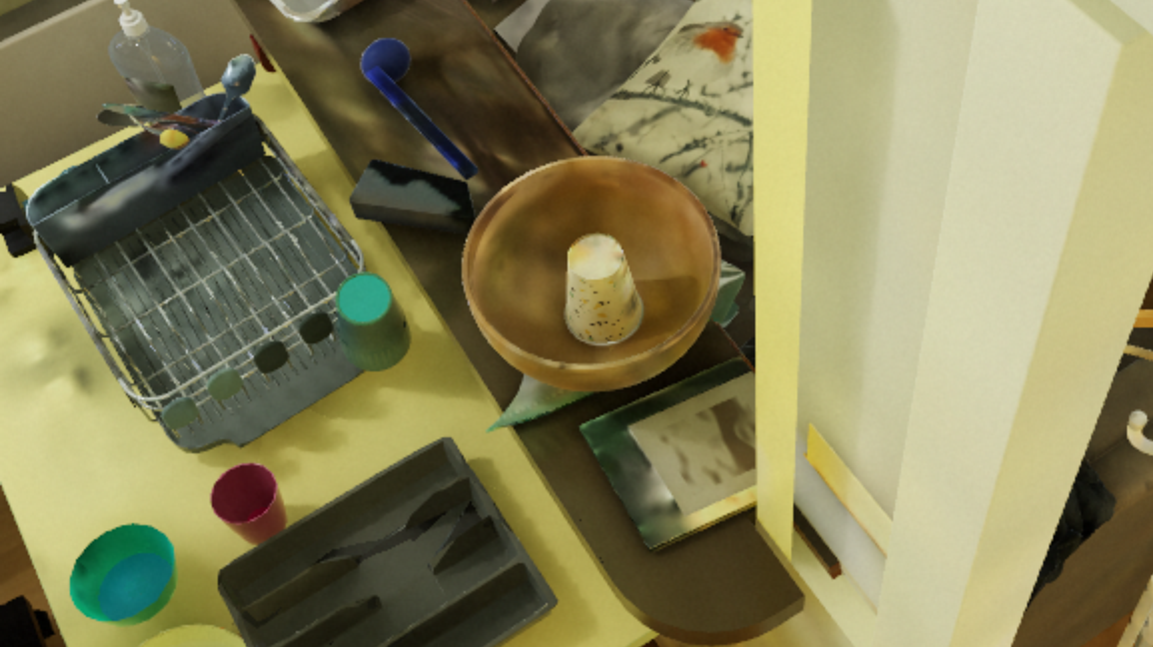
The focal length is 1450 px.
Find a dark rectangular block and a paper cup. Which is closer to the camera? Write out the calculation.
Dark rectangular block: pixel (392, 200), depth ≈ 172.4 cm
Paper cup: pixel (606, 310), depth ≈ 156.6 cm
Depths: 156.6 < 172.4
Closer to the camera: paper cup
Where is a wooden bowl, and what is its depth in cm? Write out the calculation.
Position in the image: (506, 238)
Edges: (462, 273), (721, 273)
Apparent size = 721 − 462 = 259 px
Real size ≈ 27.6 cm
Depth = focal length × real size ÷ apparent size = 1450 × 27.6 ÷ 259 = 154.5 cm
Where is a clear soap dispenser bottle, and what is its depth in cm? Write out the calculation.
Position in the image: (138, 56)
Edges: (115, 65), (167, 33)
Apparent size = √((167 − 115)² + (65 − 33)²) = 61 px
Real size ≈ 8.4 cm
Depth = focal length × real size ÷ apparent size = 1450 × 8.4 ÷ 61 = 199.7 cm
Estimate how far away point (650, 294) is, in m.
1.636
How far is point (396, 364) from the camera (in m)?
1.829
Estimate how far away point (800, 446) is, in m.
1.397
